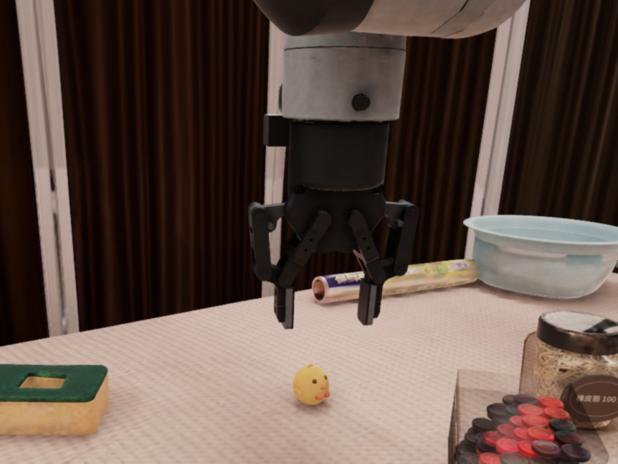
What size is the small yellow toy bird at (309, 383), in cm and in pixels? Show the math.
True size: about 3.6 cm
Edges: (300, 369), (321, 401)
Size in pixels = sqrt((321 - 300)^2 + (401 - 369)^2) = 38 px
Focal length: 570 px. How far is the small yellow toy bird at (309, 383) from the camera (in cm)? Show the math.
Depth = focal length * true size / size in pixels = 570 * 3.6 / 38 = 54.0 cm
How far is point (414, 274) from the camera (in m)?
0.875
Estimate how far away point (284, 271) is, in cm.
45.6
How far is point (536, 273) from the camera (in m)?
0.854
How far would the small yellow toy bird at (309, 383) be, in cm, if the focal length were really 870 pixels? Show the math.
Depth = focal length * true size / size in pixels = 870 * 3.6 / 38 = 82.4 cm
